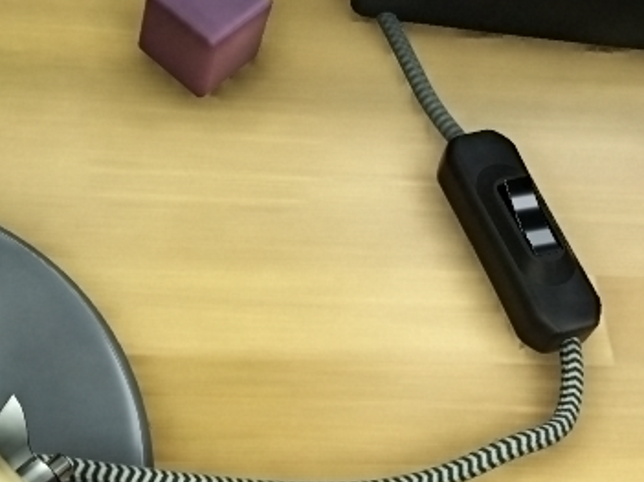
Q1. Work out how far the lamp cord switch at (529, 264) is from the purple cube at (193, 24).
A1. 107 mm

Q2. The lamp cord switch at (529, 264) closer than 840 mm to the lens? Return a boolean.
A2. true

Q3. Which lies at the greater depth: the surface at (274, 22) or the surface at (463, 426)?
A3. the surface at (274, 22)

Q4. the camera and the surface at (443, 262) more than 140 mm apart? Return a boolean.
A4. true

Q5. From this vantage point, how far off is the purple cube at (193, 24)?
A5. 351 mm

